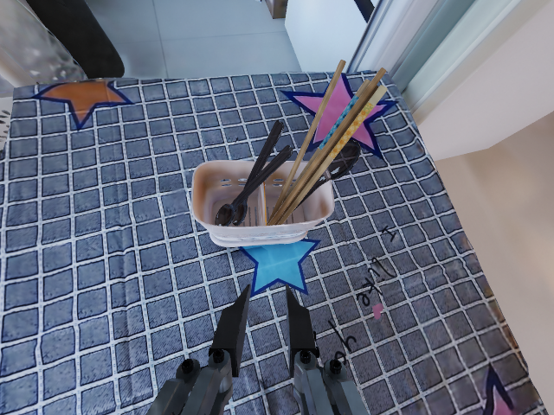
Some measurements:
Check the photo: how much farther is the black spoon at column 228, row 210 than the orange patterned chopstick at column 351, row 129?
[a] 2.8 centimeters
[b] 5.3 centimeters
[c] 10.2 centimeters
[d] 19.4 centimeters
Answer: c
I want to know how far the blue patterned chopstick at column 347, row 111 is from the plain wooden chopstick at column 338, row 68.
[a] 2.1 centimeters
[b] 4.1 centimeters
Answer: b
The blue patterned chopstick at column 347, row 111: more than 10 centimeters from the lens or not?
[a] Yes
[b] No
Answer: a
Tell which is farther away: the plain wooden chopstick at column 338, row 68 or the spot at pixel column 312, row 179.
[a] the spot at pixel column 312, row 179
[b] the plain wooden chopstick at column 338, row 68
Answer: a
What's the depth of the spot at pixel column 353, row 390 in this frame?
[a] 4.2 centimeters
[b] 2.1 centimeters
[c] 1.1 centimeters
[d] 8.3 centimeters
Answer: d
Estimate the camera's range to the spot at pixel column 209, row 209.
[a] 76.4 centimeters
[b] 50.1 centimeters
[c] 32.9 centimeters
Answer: c
